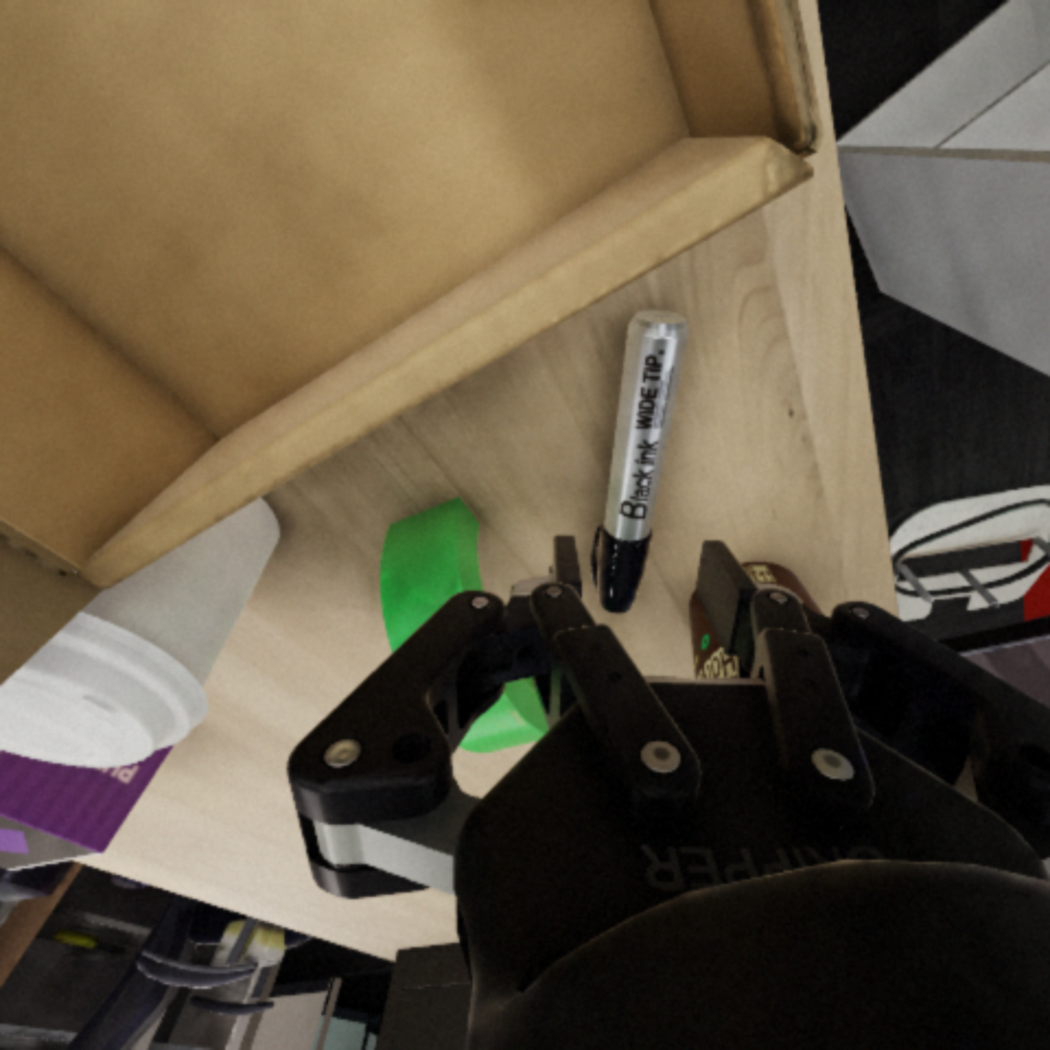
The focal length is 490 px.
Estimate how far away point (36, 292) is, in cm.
16.3
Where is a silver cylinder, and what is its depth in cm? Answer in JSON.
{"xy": [650, 436], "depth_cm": 18.1}
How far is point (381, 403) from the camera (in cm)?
11.1
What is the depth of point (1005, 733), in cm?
8.4
